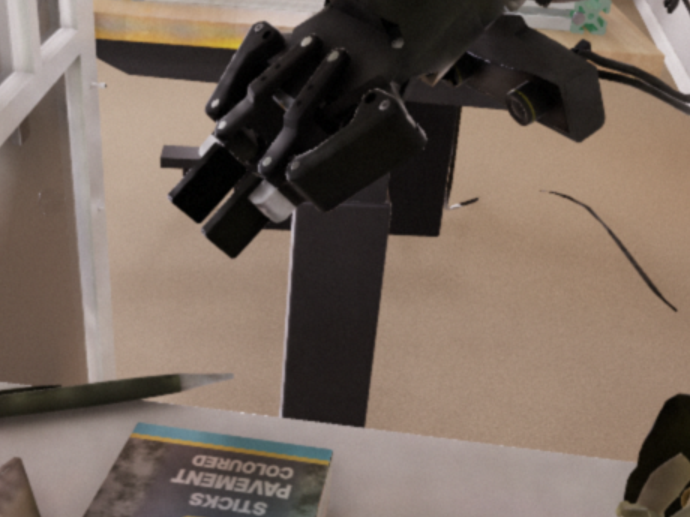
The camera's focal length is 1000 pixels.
depth of the point at (x=609, y=438) relative to the point at (x=314, y=376), how much more
(Unit: cm)
approx. 36 centimetres
Compute the depth of the point at (x=284, y=162) in camera coordinates. (Unit: cm)
approx. 45 centimetres
Could you estimate how far the point at (x=254, y=301) is from the camera? (Unit: cm)
approx. 191 centimetres
which of the point at (x=606, y=221) and the point at (x=302, y=195) does the camera see from farther away
the point at (x=606, y=221)
What distance is the point at (x=359, y=382) from the camera at? (Unit: cm)
approx. 124 centimetres
How far are the point at (x=302, y=195) and the point at (x=314, y=376) from each other? (Unit: cm)
approx. 80 centimetres
